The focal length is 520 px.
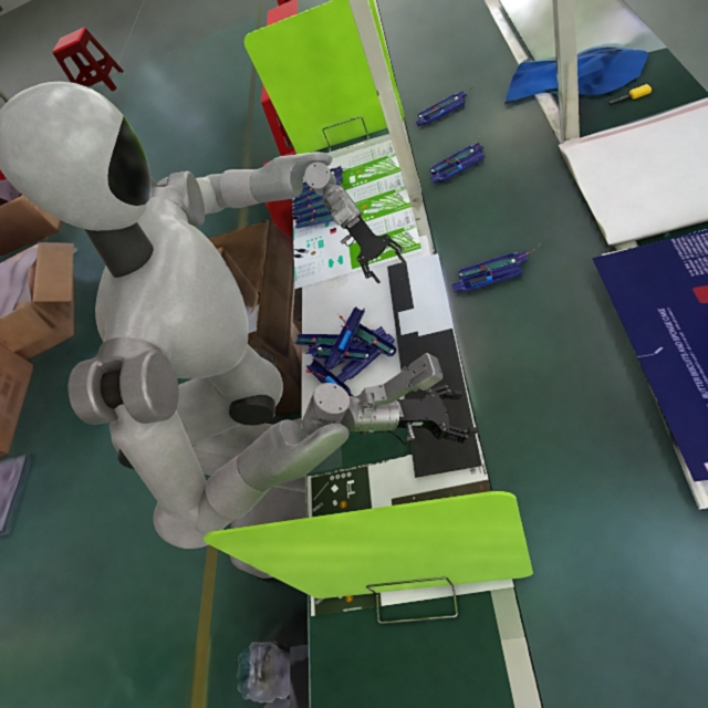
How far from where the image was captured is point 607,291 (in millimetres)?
1104

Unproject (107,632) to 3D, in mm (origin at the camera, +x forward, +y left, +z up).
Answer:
(1909, 907, -1025)

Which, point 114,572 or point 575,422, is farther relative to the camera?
point 114,572

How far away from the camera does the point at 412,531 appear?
0.67 m

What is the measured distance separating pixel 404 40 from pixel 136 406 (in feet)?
6.38

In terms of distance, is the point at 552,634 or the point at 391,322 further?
the point at 391,322

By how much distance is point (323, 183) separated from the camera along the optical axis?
1149mm

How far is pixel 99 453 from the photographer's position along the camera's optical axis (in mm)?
2417

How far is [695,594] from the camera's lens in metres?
0.81

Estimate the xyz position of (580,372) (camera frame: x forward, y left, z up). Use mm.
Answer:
(1072, -468, -38)

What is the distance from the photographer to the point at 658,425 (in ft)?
3.17

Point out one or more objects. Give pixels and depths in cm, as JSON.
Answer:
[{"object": "battery shell", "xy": [342, 343], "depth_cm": 124.0}, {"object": "lime green board", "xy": [469, 540], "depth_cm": 70.4}]

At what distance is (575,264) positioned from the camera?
1.22m

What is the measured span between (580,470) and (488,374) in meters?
0.27

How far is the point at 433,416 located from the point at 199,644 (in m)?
1.42

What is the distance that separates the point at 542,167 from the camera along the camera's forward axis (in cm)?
143.1

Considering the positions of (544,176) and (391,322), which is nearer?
(391,322)

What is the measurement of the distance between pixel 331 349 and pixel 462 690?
725 mm
